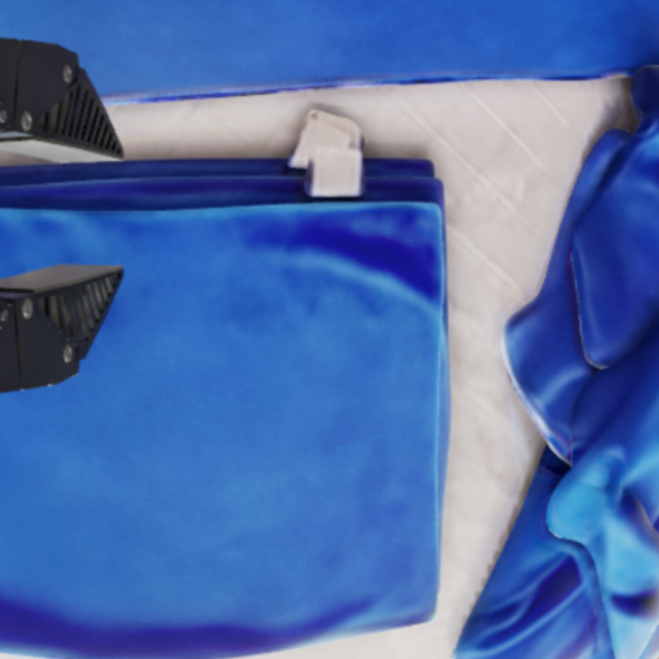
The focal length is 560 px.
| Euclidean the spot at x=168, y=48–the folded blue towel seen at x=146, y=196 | 3.0 inches |
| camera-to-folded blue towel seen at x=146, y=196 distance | 9.9 inches |
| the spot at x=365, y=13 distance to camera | 10.5 inches |
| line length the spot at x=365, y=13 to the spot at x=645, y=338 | 10.4 inches |
